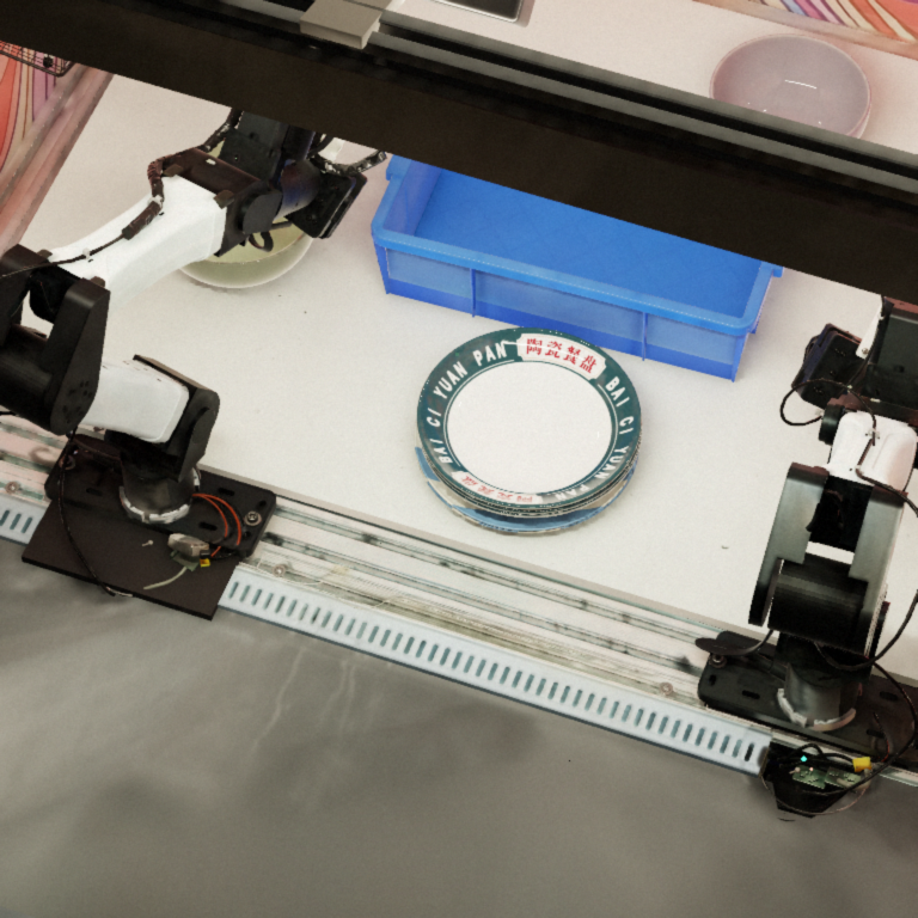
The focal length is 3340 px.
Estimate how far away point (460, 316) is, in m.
3.090
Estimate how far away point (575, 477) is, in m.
2.942
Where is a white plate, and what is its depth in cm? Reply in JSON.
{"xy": [546, 391], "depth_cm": 300.1}
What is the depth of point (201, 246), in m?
2.729
